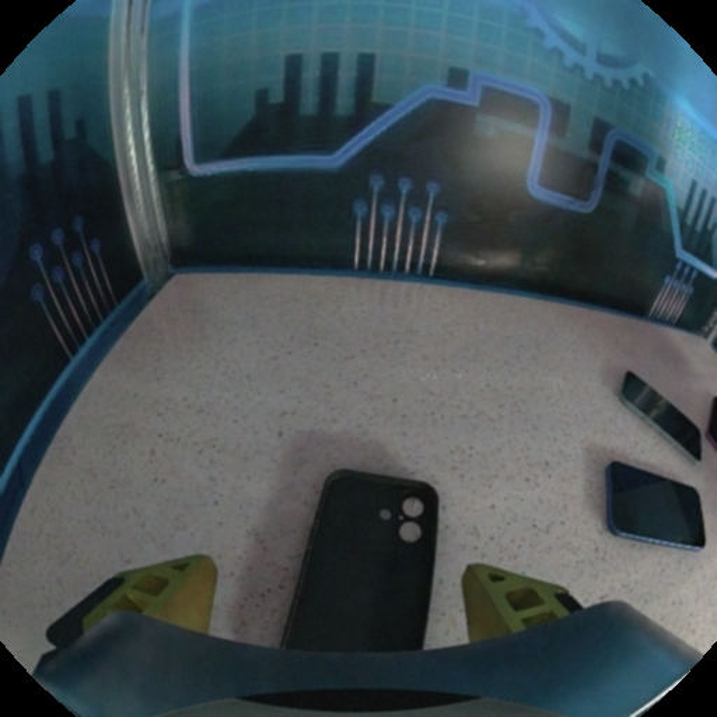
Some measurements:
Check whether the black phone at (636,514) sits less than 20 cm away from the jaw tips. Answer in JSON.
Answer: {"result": false}
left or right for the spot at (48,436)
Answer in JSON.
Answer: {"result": "left"}
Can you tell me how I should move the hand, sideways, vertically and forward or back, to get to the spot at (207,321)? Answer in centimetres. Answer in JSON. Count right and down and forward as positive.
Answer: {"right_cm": -15.8, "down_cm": -4.1, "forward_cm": 24.9}
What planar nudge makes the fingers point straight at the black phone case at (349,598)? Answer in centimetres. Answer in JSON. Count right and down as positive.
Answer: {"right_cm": 0.3, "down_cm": 6.5}
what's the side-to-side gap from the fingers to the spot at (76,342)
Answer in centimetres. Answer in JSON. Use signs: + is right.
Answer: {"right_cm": -33.3}
